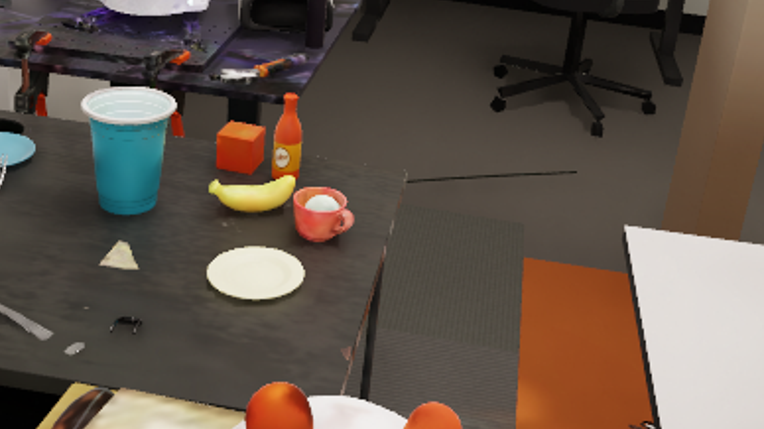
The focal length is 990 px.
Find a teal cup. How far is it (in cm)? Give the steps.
Pixel: (132, 191)
Edges: (128, 86), (128, 214)
Span in the image = 214 − 86 = 128 px
True span ≈ 14.5 cm
Depth = focal length × true span / span in the image = 990 × 14.5 / 128 = 112.1 cm
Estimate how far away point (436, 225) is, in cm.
271.7
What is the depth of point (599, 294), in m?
2.47
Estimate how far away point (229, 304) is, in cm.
96.5
